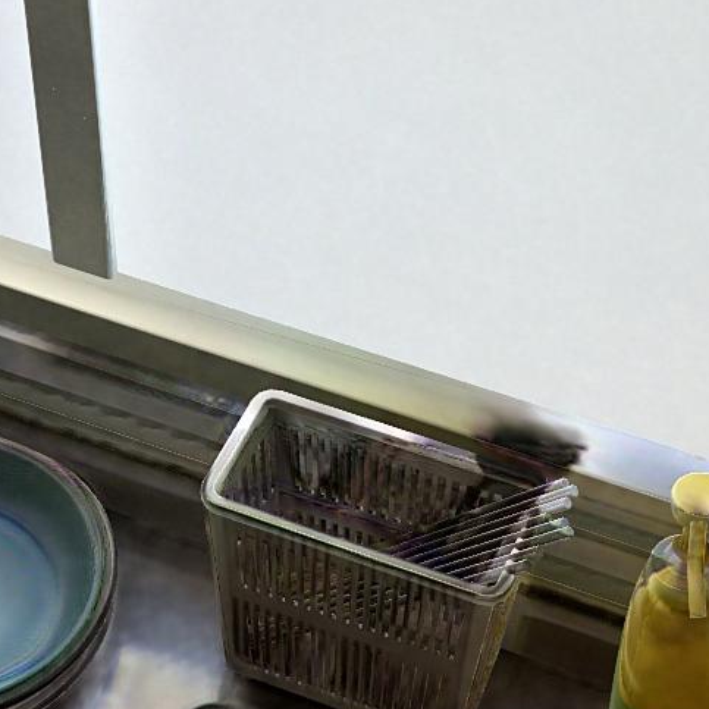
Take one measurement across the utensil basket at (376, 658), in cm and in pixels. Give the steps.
True size ≈ 16.5 cm
Opposite edges: (204, 520), (509, 619)
Size in the image = √((509 − 204)² + (619 − 520)²) = 321 px
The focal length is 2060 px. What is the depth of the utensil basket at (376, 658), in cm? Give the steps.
Depth = focal length × true size / size in the image = 2060 × 16.5 / 321 = 105.9 cm
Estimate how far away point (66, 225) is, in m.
1.175
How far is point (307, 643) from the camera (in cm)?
117.3
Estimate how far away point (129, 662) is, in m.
1.175
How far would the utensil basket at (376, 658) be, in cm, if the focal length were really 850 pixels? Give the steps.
Depth = focal length × true size / size in the image = 850 × 16.5 / 321 = 43.7 cm
